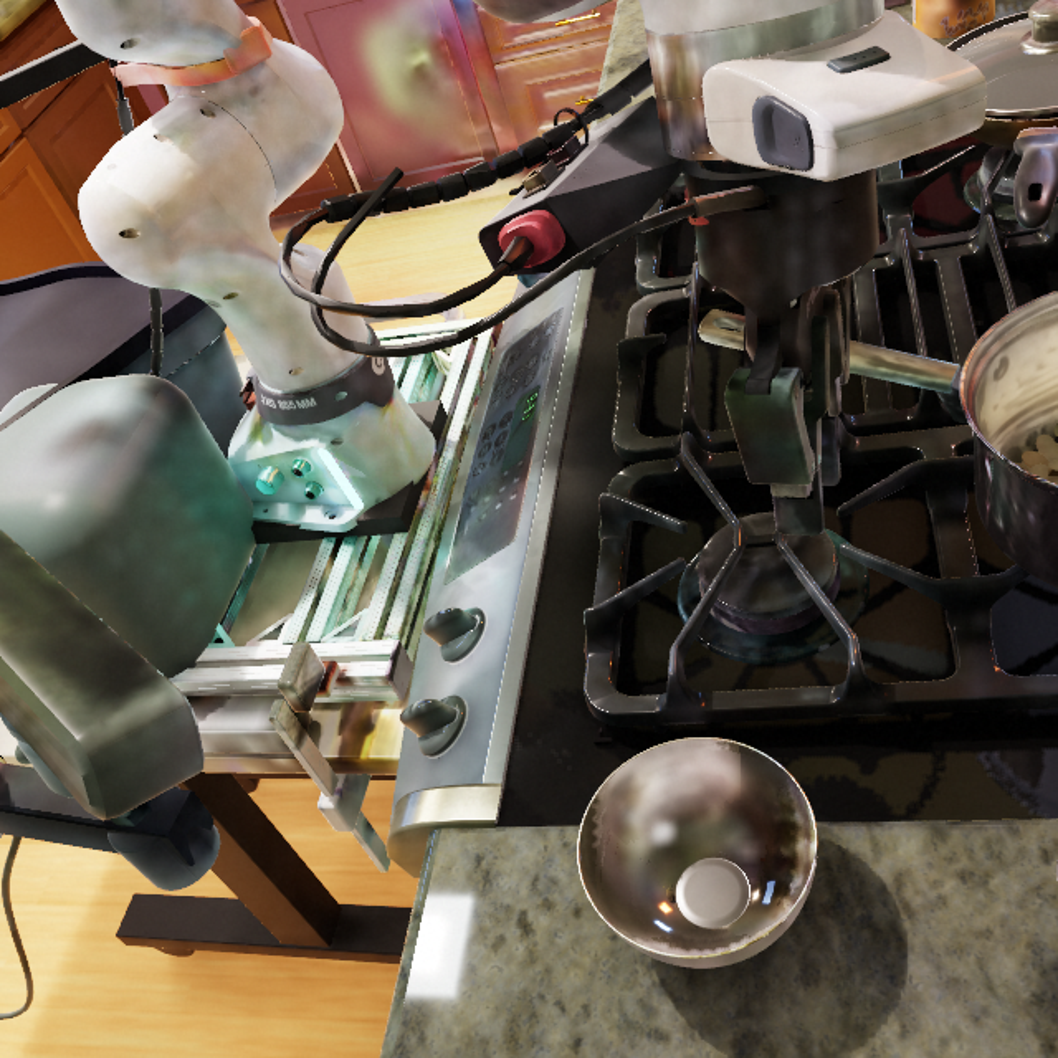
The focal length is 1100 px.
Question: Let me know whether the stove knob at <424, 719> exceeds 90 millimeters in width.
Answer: No.

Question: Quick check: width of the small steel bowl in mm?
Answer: Probably around 124 millimeters.

